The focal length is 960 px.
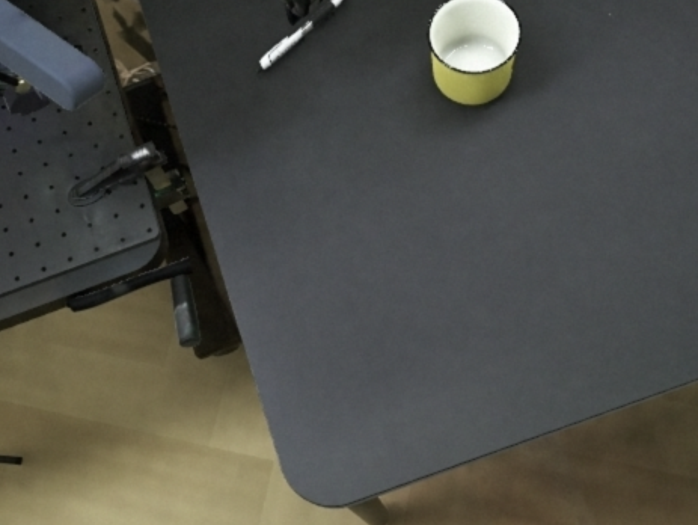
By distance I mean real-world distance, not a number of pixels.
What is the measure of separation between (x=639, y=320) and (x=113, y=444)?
42.30 inches

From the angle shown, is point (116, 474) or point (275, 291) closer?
point (275, 291)

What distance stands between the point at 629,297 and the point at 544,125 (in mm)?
206

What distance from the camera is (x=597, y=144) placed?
102.7 centimetres

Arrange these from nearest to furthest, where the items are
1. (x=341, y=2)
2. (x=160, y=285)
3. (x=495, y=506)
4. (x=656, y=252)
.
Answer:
(x=656, y=252), (x=341, y=2), (x=495, y=506), (x=160, y=285)

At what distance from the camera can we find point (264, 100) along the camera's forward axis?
1.08 m

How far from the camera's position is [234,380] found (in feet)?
5.72

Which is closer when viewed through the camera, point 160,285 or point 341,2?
point 341,2

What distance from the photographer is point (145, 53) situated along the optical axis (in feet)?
6.46

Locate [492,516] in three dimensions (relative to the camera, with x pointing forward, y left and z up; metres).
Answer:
(1.632, -0.239, -0.425)

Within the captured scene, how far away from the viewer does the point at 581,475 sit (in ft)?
5.38

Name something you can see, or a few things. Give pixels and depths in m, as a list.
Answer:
- yellow mug (480, 50): 1.068 m

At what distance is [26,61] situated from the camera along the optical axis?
2.310 ft

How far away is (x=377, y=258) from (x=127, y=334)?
90.4 centimetres

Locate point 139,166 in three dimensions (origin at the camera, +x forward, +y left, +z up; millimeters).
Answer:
(1041, 228, 104)

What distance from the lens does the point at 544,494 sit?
1635mm

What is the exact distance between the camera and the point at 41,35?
715 mm

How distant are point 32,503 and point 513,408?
1.08 meters
